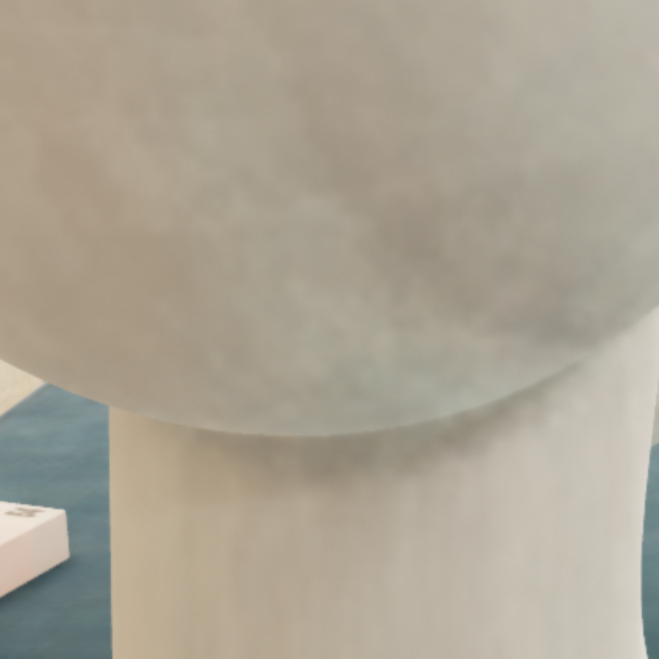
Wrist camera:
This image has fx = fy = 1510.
Q: Between pixel (33, 119) and pixel (528, 620), which is further from where the shot was taken?
A: pixel (528, 620)
Q: What is the depth value of pixel (511, 650)? (Unit: cm)
A: 16.4 cm
Q: Which one is less deep in the scene, pixel (249, 394) or pixel (448, 52)?
A: pixel (448, 52)
Q: What is the depth value of pixel (63, 60)? (Unit: cm)
A: 9.7 cm
Q: What is the distance between the camera and pixel (394, 225)? (Unit: cm)
A: 10.8 cm
